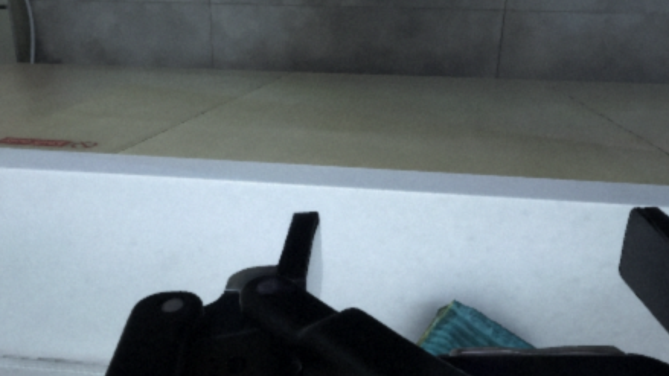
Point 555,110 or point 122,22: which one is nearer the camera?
Point 555,110.
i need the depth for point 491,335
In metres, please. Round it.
0.34 m.
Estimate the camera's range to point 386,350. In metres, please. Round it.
0.09 m.
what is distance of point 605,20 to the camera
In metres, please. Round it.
1.08 m.
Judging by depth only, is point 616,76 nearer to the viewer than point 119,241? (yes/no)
No.
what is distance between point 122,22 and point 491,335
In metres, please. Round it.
1.13 m.
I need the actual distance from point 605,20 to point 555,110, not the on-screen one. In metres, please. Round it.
0.47 m.
